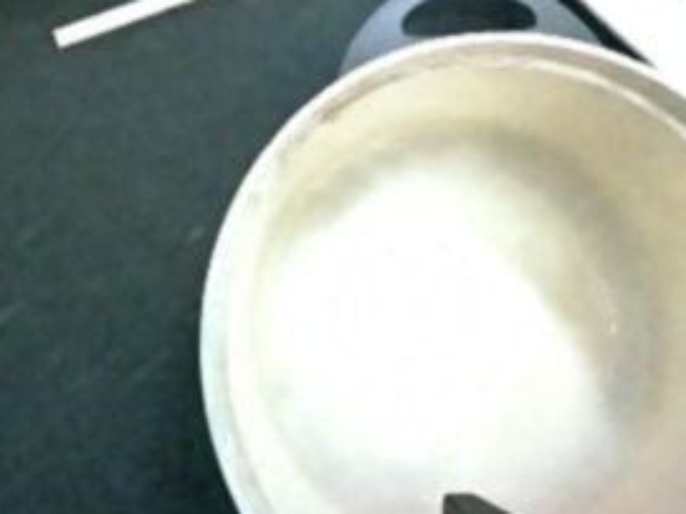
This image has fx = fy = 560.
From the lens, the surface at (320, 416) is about 15.9 cm away.
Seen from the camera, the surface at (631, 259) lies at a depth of 16.1 cm.
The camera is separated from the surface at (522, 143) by 15.8 cm.
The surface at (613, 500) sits 14.9 cm from the camera.
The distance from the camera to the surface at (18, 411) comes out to 15.4 cm.
